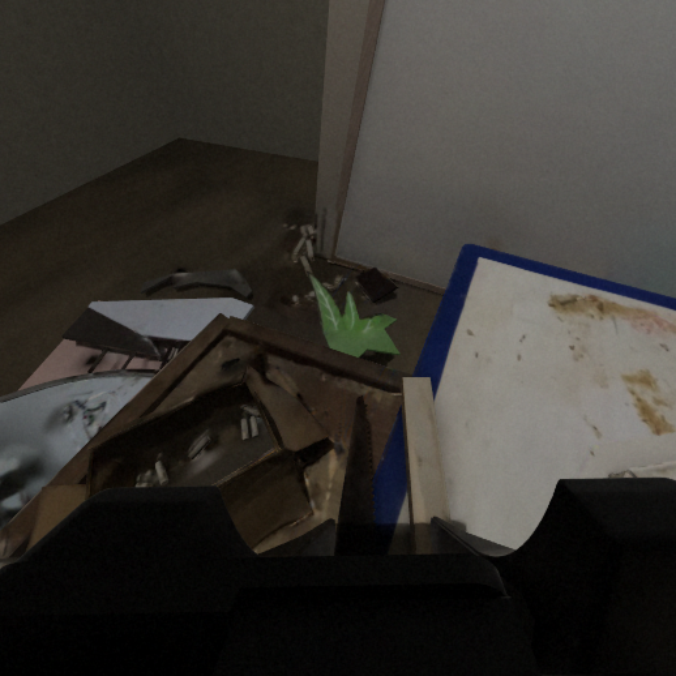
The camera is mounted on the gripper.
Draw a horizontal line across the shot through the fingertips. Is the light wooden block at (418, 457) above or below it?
The light wooden block at (418, 457) appears above the fingertips in the shot.
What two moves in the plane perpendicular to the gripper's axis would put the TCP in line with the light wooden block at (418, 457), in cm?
Move the gripper 3.0 cm right and 3.4 cm down.
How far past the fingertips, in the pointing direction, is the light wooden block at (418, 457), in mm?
I'd say 83 mm.
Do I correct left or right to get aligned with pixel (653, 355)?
I'm going with right.
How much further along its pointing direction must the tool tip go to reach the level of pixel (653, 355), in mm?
Something like 191 mm.
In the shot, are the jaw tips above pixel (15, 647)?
Yes.
